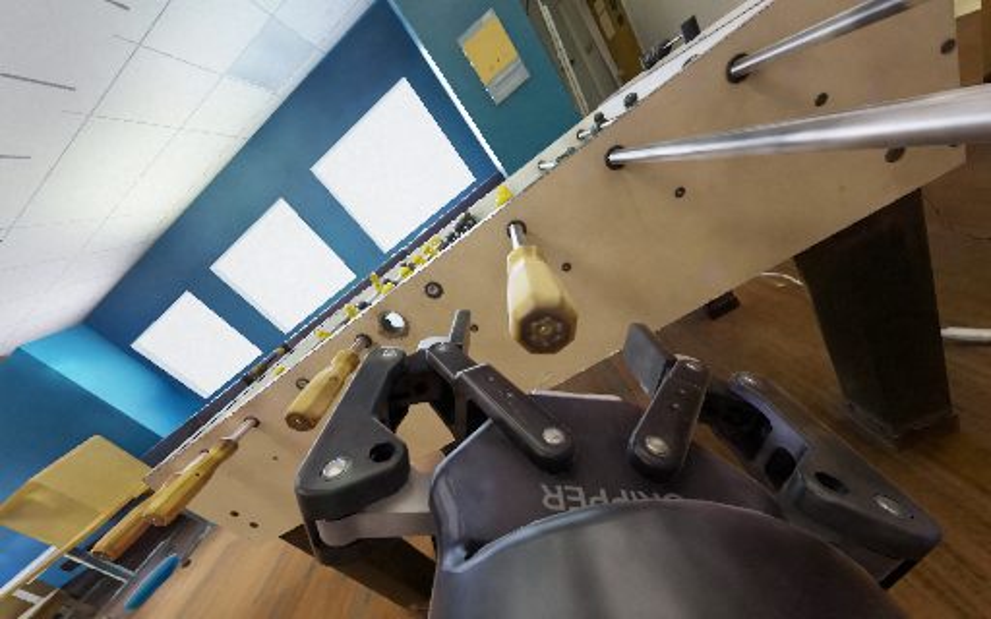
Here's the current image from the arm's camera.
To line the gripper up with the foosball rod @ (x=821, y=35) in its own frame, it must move 0.179 m up.
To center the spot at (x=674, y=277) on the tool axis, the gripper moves 0.224 m to the right and 0.058 m down.
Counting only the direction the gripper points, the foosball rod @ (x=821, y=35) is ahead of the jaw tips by 0.160 m.
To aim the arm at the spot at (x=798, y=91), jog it 0.309 m to the right and 0.164 m up.
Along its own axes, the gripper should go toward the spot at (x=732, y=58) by 0.223 m to the right and 0.193 m up.
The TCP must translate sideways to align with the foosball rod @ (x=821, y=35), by 0.228 m to the right.
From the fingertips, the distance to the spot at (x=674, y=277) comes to 0.354 m.
